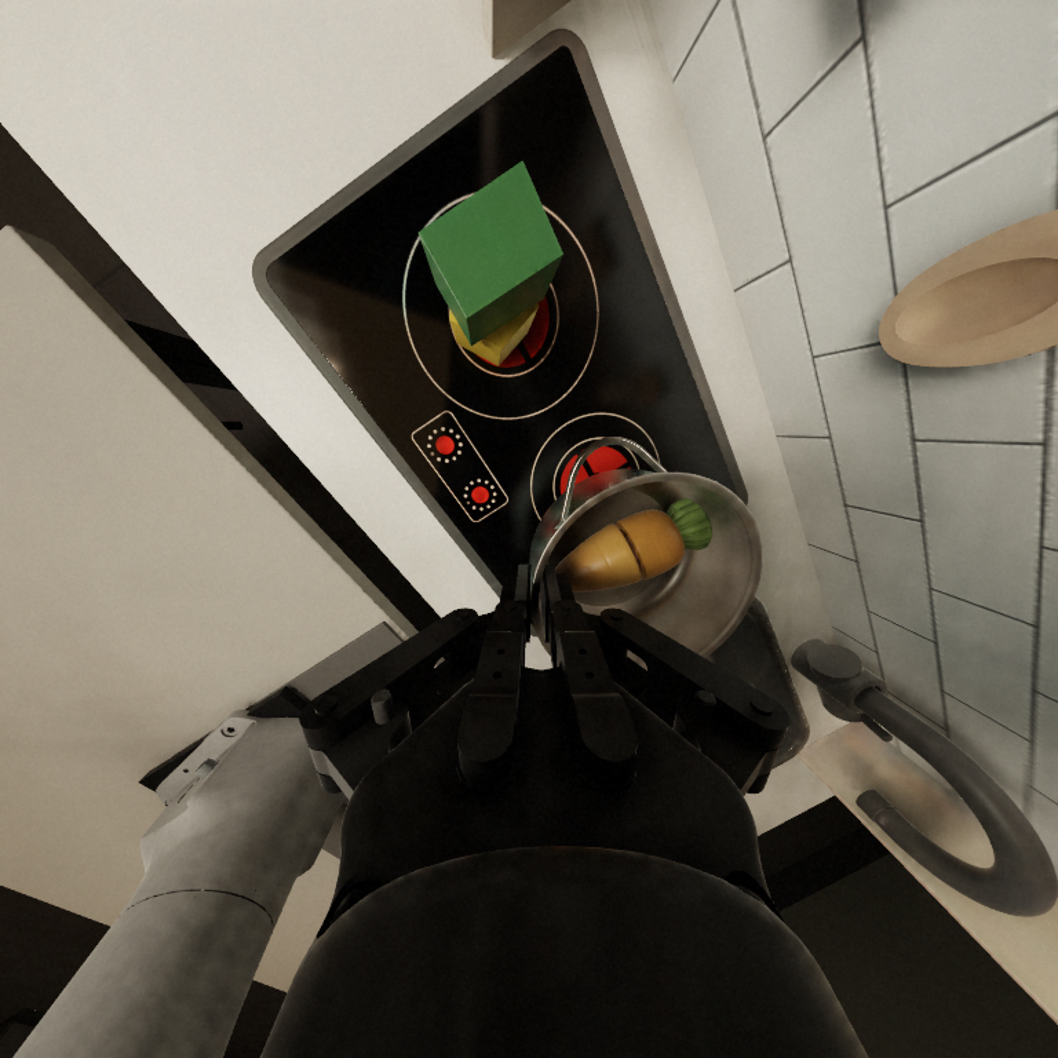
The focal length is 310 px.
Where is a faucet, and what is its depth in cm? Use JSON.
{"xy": [834, 677], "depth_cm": 24.8}
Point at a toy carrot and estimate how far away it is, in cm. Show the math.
Pixel: (616, 555)
Opposite edges: (582, 543), (611, 588)
Apparent size = √((611 - 582)² + (588 - 543)²) = 54 px
Real size ≈ 3.0 cm
Distance from the camera = focal length × real size / apparent size = 310 × 3.0 / 54 = 17.2 cm
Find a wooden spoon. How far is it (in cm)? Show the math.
Pixel: (982, 292)
Opposite edges: (960, 249), (997, 362)
Apparent size = √((997 - 960)² + (362 - 249)²) = 119 px
Real size ≈ 3.7 cm
Distance from the camera = focal length × real size / apparent size = 310 × 3.7 / 119 = 9.6 cm
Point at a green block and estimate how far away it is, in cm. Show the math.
Pixel: (474, 241)
Opposite edges: (439, 291), (548, 219)
Apparent size = √((548 - 439)² + (291 - 219)²) = 131 px
Real size ≈ 4.4 cm
Distance from the camera = focal length × real size / apparent size = 310 × 4.4 / 131 = 10.4 cm
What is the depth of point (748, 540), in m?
0.15
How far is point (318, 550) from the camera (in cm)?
32.1
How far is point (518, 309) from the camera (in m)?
0.13
